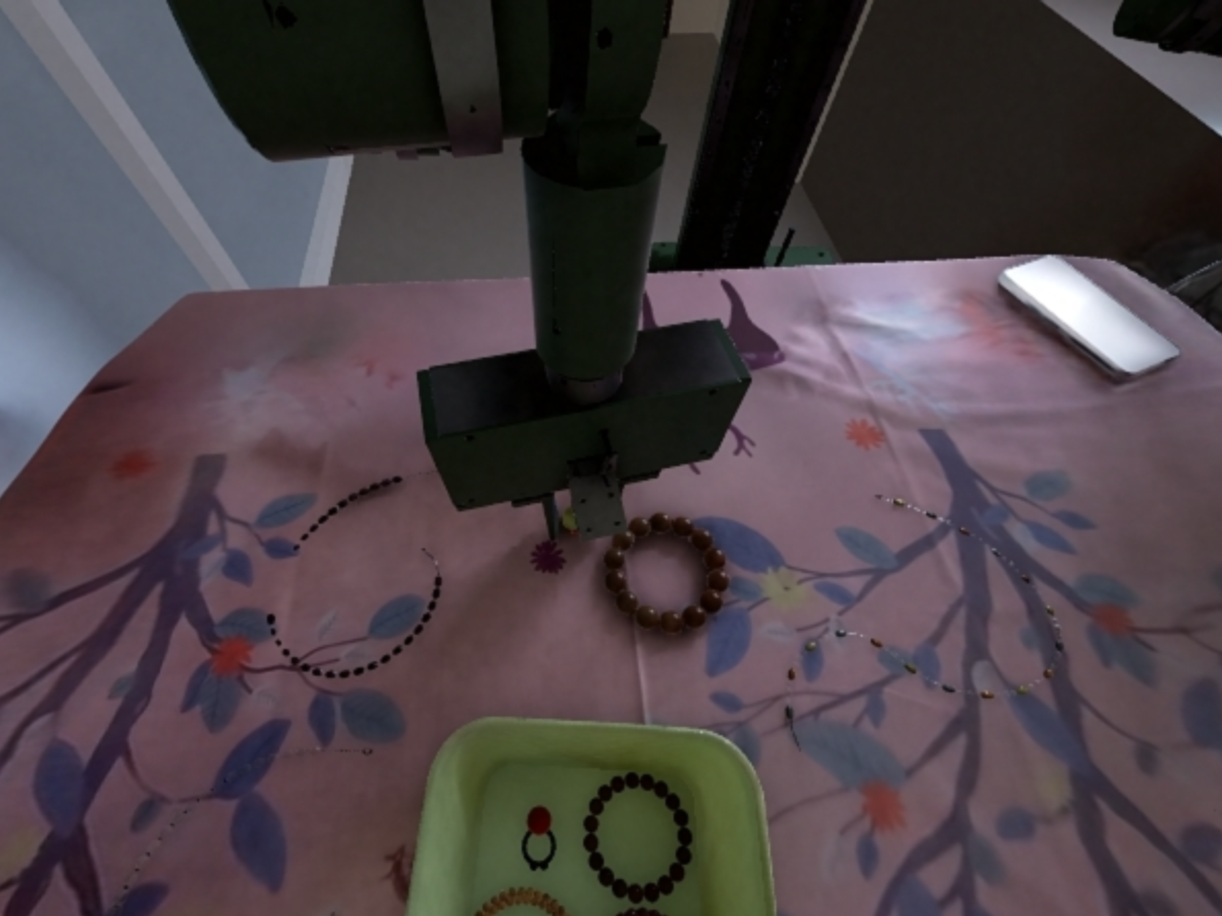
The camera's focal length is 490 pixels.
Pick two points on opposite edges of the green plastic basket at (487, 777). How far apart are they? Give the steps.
Real size ≈ 17.7 cm
Edge pixels: (415, 851), (770, 851)
Size in the image = 770 - 415 = 355 px
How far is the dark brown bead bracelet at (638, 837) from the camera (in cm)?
27.9
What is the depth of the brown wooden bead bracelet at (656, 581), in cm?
37.0
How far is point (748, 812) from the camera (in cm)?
25.9
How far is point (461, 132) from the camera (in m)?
0.114
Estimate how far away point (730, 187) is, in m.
0.742
